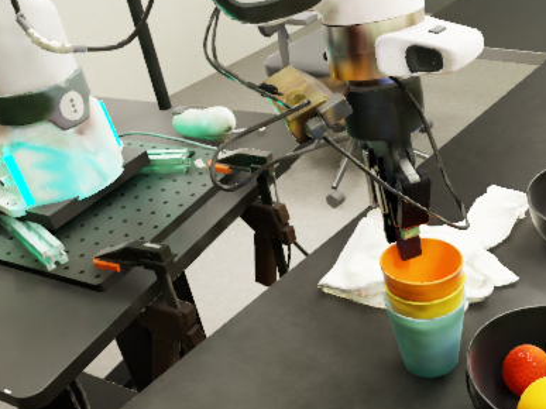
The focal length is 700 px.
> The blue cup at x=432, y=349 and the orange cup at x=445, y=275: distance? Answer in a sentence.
The distance separating the blue cup at x=432, y=349 and the orange cup at x=445, y=275 is roughly 2.9 inches.
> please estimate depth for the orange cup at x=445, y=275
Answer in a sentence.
Along the camera's viewing axis, the orange cup at x=445, y=275 is 26.7 inches out.
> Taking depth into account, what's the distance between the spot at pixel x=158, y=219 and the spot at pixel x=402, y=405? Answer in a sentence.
distance from the spot at pixel x=158, y=219 to the spot at pixel x=402, y=405 is roughly 15.2 inches
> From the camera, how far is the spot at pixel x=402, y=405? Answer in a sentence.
Looking through the camera, the spot at pixel x=402, y=405 is about 26.1 inches away.
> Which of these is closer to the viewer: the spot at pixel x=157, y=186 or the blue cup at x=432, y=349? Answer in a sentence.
Of the two, the spot at pixel x=157, y=186 and the blue cup at x=432, y=349, the one nearest the camera is the blue cup at x=432, y=349.
